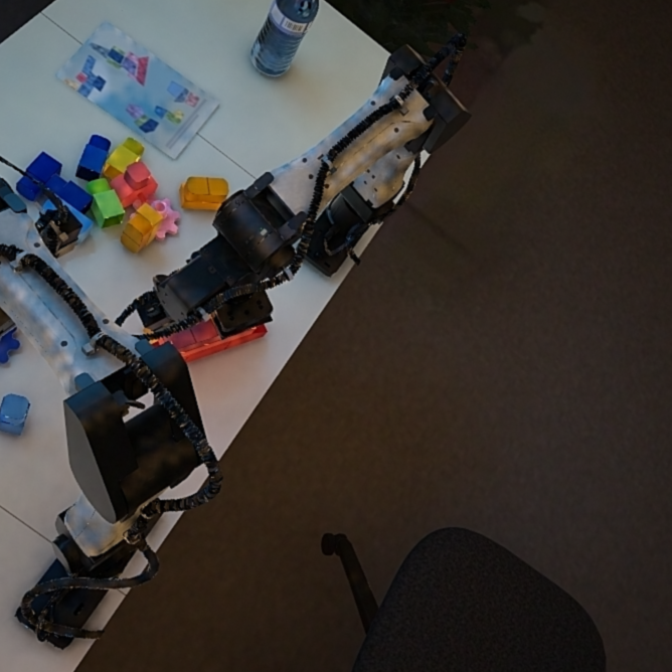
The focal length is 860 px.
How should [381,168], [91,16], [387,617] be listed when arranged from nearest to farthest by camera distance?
[381,168] < [91,16] < [387,617]

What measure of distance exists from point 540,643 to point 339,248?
2.581ft

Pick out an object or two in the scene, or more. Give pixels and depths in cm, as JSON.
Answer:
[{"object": "small yellow-orange block", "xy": [190, 190], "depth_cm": 119.7}, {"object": "dark blue block", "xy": [76, 200], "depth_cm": 113.2}, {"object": "green block", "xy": [108, 198], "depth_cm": 115.2}, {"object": "water bottle", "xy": [282, 35], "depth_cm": 129.8}, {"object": "light blue rectangular sheet", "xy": [115, 65], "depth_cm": 126.9}, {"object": "red block", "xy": [142, 181], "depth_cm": 115.4}]

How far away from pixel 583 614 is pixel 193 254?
103.1 centimetres

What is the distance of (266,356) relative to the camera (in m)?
1.19

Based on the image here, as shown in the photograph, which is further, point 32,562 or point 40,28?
point 40,28

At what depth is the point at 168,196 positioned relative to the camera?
4.021 feet

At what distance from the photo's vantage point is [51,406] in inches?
41.43

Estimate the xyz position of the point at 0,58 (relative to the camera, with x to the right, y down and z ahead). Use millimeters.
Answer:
(-470, -389, 1200)

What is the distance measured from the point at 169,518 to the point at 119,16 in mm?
764

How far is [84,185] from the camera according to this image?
1179 millimetres

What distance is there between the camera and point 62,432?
1046mm

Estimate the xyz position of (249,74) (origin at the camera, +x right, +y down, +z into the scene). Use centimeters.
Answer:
(-13.7, -41.5, 136.5)

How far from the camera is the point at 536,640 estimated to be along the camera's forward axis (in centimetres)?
150.7

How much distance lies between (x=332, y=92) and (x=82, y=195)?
485 mm

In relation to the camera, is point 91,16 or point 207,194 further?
point 91,16

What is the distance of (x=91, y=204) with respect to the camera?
116.0cm

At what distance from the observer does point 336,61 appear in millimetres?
1449
